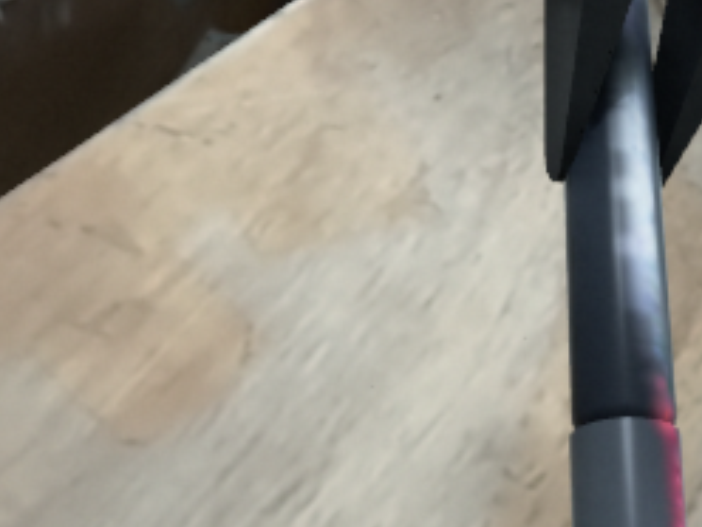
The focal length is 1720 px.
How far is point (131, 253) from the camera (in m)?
0.421
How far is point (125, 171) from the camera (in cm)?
43.5
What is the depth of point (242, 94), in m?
0.465
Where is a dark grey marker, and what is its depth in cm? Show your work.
Position in the image: (621, 270)
Edge pixels: (563, 198), (661, 195)
Apparent size = √((661 - 563)² + (198 - 195)²) = 98 px
Real size ≈ 1.4 cm
Distance from the camera = focal length × real size / apparent size = 1720 × 1.4 / 98 = 24.6 cm
